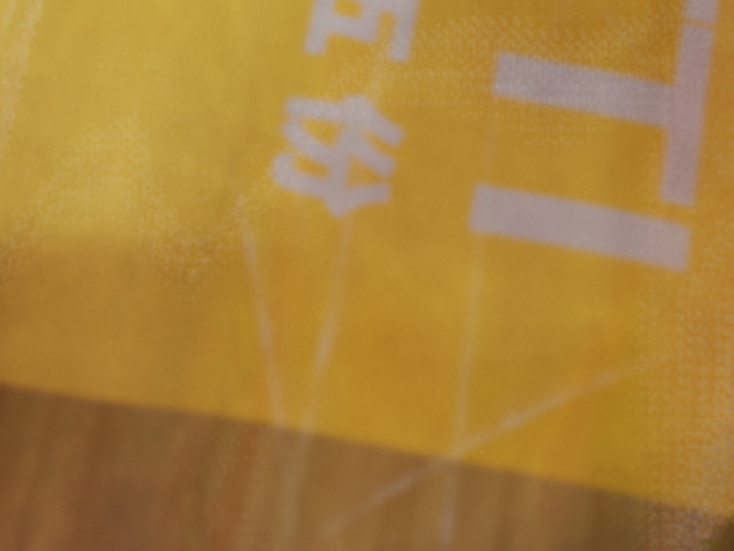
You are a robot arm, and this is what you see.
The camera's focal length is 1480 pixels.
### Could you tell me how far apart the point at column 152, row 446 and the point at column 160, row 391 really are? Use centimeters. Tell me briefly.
It comes to 0.4 cm.

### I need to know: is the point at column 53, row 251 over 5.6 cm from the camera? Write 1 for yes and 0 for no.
1

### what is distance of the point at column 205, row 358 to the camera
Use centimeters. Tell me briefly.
Maybe 9.4 cm.

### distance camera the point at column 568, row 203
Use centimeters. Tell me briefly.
Roughly 10.0 cm from the viewpoint.

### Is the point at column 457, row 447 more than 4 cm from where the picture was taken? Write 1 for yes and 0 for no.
1

